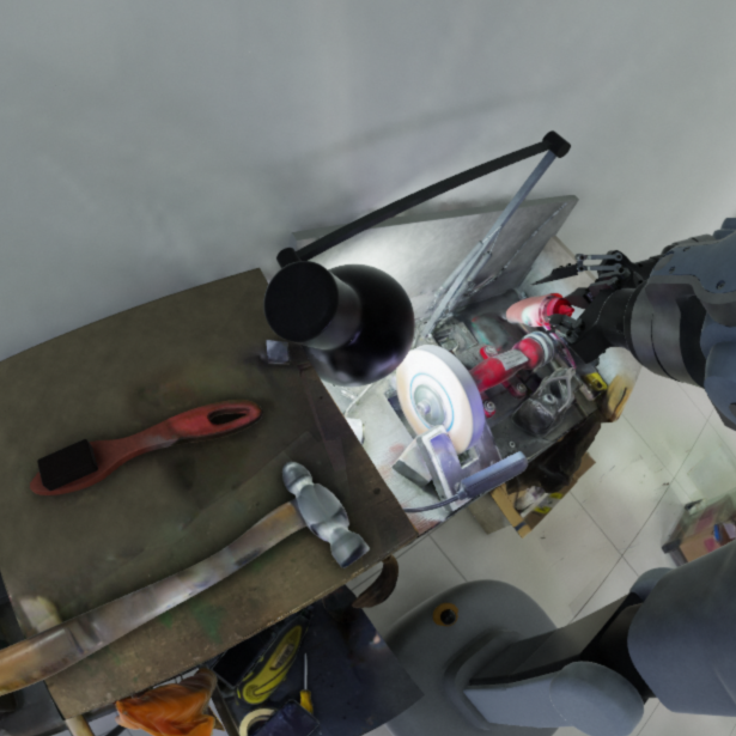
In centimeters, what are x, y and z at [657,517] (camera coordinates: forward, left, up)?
(154.8, -128.3, -69.3)

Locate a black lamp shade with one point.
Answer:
[364,310]

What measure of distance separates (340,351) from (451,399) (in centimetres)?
17.7

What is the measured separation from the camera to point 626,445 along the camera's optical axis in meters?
1.74

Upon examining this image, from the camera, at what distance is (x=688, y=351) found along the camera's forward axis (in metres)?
0.19

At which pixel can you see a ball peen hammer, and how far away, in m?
(144, 602), 0.230 m

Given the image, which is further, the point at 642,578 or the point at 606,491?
the point at 606,491

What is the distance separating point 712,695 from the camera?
0.826ft

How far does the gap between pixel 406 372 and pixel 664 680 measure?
1.665 feet

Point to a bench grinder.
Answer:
(436,391)

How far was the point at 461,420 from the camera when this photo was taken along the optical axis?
488 millimetres

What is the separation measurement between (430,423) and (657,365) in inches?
13.18

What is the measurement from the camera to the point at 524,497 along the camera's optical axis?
1.28 meters

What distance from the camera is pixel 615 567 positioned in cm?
138.8

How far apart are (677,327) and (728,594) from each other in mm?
296

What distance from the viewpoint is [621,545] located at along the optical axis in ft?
4.75

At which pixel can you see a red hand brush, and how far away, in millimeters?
[78,463], 263 millimeters

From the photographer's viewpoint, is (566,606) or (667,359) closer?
(667,359)

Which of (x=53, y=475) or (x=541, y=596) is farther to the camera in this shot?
(x=541, y=596)

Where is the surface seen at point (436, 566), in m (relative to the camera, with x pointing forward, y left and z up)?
(1.303, -0.207, -0.655)

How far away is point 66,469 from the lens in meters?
0.26
